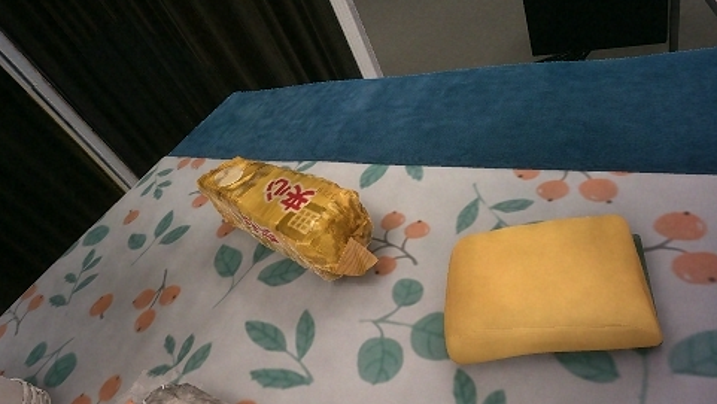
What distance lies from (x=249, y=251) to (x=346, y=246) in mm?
120

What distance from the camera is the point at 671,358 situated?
21.1cm

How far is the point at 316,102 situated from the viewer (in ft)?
1.785

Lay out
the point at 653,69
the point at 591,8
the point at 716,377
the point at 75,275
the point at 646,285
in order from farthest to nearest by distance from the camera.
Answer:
the point at 591,8 → the point at 75,275 → the point at 653,69 → the point at 646,285 → the point at 716,377

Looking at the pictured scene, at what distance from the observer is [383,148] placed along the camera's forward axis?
0.423 m

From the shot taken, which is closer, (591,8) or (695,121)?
(695,121)

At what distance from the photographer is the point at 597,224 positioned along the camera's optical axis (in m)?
0.241

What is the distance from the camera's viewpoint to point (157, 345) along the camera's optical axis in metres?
0.356

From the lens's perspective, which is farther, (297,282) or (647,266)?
(297,282)

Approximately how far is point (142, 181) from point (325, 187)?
1.145ft

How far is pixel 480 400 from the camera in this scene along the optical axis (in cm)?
23.1

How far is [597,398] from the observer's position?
211mm

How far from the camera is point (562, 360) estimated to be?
0.752 feet

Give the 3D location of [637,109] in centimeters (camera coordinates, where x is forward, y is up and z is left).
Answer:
(32.9, 6.7, -20.2)

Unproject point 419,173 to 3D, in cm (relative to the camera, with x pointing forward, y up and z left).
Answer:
(37.5, 2.3, -5.0)

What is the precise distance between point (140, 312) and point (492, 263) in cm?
30.4

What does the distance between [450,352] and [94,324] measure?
0.329 metres
